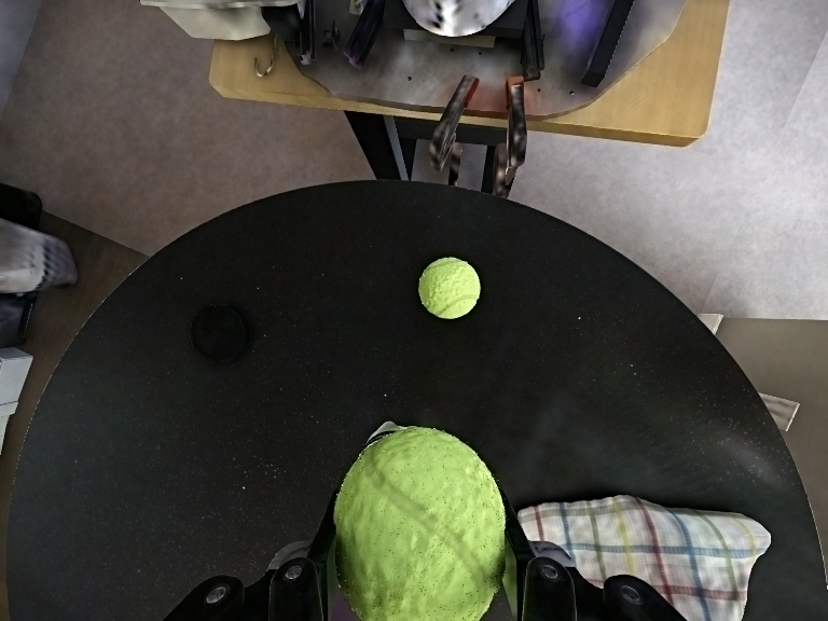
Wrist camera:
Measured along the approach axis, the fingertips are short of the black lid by 24.8 centimetres.
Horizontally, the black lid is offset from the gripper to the left.
